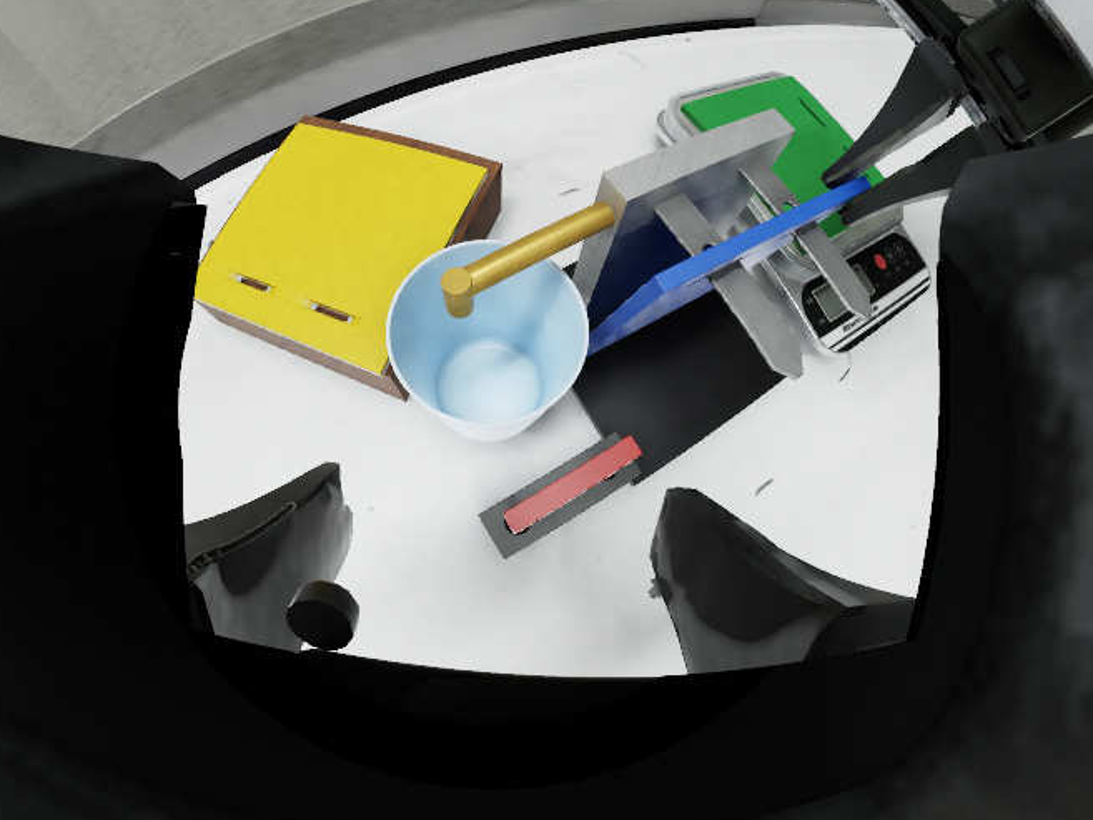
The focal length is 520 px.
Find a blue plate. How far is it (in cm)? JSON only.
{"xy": [759, 242], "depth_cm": 14.6}
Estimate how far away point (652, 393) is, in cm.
25.9
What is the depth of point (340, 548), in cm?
11.4
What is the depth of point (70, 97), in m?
0.228
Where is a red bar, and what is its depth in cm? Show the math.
Location: (526, 511)
Edges: (507, 525), (636, 444)
Size in pixels = √((636 − 507)² + (525 − 444)²) = 152 px
Real size ≈ 5.9 cm
Depth = focal length × real size ÷ size in pixels = 520 × 5.9 ÷ 152 = 20.2 cm
